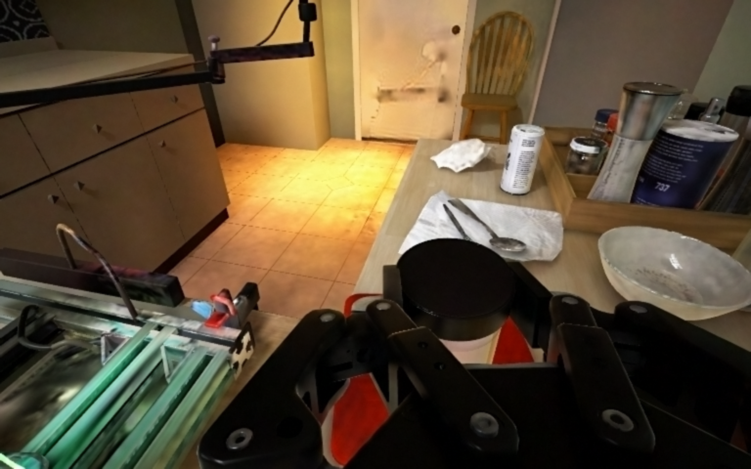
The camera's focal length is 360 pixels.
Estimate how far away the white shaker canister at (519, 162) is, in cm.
60.8
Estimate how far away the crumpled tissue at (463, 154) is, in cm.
70.0
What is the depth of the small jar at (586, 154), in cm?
61.3
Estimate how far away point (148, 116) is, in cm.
159.1
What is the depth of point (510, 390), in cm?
8.6
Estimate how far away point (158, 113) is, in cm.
164.5
